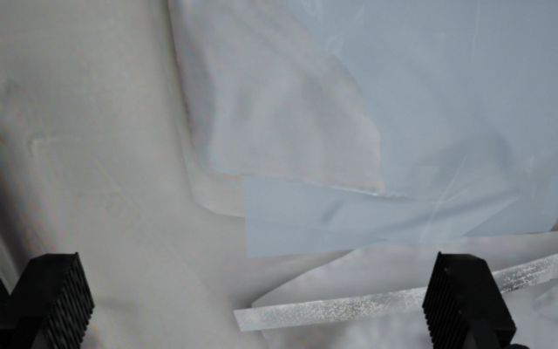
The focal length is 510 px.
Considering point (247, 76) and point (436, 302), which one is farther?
point (247, 76)

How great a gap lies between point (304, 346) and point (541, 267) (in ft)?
0.405

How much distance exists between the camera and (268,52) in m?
0.192

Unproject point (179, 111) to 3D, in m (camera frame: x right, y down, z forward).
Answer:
(-0.041, -0.026, 0.209)

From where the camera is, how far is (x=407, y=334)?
10.33 inches

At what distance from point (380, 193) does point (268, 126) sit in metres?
0.058

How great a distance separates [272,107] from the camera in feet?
0.663

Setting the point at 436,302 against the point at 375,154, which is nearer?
the point at 436,302

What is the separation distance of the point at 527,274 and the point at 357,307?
8.0 centimetres

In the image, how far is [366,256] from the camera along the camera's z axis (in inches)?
9.64

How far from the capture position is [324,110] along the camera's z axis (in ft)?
0.665

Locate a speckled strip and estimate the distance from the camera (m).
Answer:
(366, 304), 0.247 m

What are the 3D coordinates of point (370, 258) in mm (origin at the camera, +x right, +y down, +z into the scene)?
(44, 40, 245)

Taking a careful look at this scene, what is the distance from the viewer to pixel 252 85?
0.649 ft

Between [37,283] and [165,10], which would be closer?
[37,283]

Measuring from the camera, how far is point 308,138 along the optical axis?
0.685 feet

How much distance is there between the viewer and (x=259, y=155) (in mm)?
212
